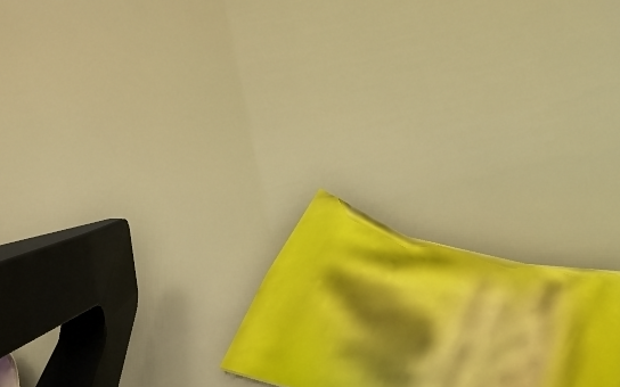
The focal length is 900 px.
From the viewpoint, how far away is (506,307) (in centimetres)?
13.7

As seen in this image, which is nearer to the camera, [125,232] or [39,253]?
[39,253]

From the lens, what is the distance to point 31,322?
100 millimetres

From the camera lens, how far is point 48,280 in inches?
4.09

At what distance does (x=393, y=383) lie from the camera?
13.7 cm

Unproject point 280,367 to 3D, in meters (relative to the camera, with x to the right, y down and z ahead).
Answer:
(-0.004, 0.027, 0.140)

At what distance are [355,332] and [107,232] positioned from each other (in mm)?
41

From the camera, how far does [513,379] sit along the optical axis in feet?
0.438

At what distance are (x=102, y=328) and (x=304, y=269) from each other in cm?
3.5

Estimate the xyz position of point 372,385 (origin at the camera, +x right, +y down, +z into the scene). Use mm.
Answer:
(10, 29, 138)

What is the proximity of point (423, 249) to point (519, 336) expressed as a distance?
0.020 metres

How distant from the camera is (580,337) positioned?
0.439 ft

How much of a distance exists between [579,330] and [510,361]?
1.2 centimetres

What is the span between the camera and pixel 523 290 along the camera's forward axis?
13.8 cm

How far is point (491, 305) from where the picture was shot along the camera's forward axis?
0.449 ft
